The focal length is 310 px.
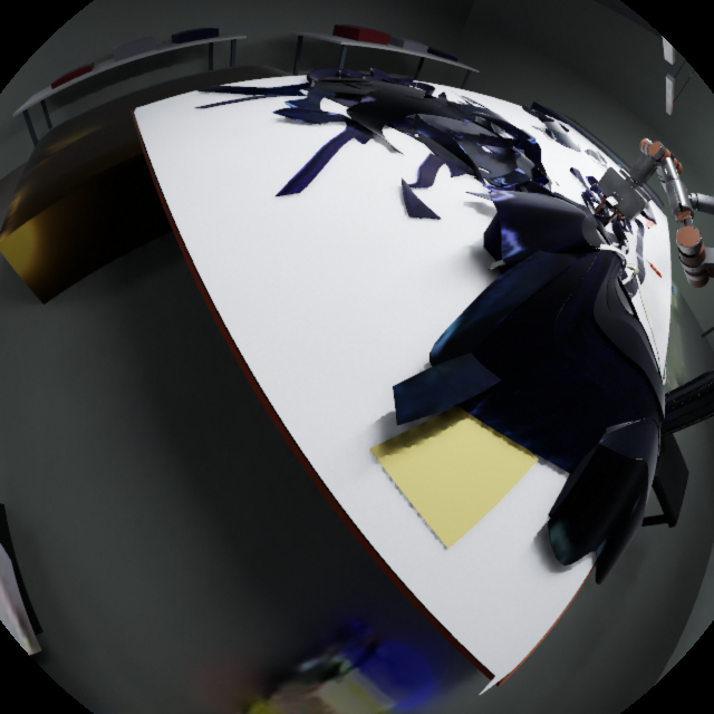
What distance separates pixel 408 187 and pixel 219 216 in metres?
0.315

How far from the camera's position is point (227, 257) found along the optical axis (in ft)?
1.103

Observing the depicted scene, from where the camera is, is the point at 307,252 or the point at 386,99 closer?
the point at 307,252

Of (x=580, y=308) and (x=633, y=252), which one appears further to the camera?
(x=633, y=252)

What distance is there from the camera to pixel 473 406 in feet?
0.991

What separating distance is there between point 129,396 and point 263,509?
64.7cm

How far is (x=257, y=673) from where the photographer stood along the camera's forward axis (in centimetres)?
58.2

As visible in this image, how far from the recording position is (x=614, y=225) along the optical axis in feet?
2.274

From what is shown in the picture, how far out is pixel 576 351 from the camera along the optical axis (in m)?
0.312

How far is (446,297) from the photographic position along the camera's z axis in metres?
0.374

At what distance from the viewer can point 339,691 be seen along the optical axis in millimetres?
594

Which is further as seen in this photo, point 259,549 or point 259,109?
point 259,549

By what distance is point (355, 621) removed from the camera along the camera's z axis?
74.2 centimetres

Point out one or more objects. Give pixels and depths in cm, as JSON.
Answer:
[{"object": "pale yellow paper", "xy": [481, 470], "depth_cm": 27.9}]

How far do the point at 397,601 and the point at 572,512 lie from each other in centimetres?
86.5

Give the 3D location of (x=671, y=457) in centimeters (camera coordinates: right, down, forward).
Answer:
(130.2, 41.9, 73.2)

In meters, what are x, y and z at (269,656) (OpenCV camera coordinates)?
(-0.287, 0.982, 0.627)

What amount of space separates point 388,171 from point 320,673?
1424 mm
